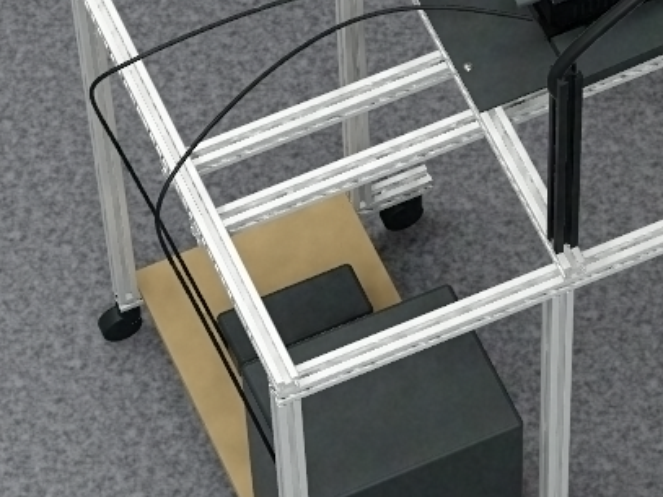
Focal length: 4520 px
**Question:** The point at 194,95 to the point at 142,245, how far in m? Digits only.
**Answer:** 0.18

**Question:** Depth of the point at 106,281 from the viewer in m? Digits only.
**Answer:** 4.45

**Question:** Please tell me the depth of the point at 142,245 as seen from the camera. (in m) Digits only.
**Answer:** 4.47

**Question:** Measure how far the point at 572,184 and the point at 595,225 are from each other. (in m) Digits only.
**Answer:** 0.85

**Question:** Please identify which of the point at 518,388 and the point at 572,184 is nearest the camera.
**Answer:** point at 572,184

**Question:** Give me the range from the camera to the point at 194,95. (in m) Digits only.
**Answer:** 4.55

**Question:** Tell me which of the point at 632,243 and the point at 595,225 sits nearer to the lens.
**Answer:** point at 632,243

